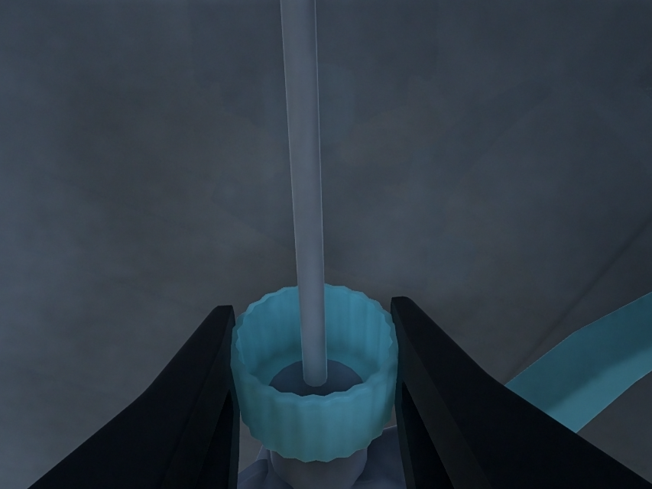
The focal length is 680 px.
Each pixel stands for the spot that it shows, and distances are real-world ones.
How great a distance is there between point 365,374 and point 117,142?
7.6 cm

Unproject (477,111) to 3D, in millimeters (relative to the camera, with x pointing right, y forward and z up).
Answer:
(33, 149, 29)

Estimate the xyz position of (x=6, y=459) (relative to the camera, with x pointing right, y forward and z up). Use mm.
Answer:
(-104, 216, -70)

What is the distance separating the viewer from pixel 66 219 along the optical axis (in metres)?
0.163

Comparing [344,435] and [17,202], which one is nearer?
[344,435]

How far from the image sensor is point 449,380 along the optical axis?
0.277 ft

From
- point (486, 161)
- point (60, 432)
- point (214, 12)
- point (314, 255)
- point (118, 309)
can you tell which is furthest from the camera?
point (60, 432)

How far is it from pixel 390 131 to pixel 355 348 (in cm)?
5.1

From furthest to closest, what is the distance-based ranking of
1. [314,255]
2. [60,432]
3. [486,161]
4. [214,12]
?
1. [60,432]
2. [486,161]
3. [214,12]
4. [314,255]

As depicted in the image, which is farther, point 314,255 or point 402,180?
point 402,180

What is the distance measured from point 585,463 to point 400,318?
43 millimetres

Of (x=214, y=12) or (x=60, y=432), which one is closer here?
(x=214, y=12)

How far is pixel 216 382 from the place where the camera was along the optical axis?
95 millimetres

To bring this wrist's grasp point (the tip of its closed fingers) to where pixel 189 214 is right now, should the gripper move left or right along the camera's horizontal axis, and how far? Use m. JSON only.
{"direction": "left", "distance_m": 0.031}

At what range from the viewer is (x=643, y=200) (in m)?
0.164

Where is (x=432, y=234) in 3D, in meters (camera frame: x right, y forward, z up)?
(0.026, 0.168, 0.002)

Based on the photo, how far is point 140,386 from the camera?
198 mm

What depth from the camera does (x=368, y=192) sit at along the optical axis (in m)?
0.161

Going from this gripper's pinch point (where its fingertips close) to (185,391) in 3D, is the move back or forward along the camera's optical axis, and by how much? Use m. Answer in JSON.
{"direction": "back", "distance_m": 0.037}

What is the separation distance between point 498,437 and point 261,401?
44 millimetres

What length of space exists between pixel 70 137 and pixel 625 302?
14.6 cm

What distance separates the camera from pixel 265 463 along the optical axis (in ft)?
0.430

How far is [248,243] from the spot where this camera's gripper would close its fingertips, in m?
0.052

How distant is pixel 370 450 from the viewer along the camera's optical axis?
0.429 ft

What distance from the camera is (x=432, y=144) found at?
0.504 feet

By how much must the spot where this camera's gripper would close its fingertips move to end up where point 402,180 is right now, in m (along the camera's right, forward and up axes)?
(0.020, 0.038, 0.030)

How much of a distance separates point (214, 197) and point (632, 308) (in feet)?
0.302
